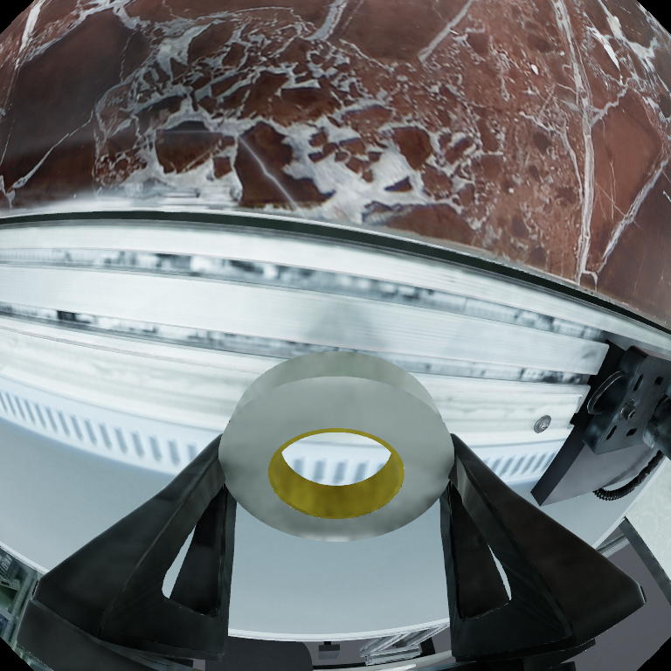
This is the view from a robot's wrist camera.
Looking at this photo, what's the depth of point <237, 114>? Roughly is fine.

Roughly 3 inches.

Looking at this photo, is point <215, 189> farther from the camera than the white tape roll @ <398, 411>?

Yes.

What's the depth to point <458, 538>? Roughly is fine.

Roughly 3 inches.

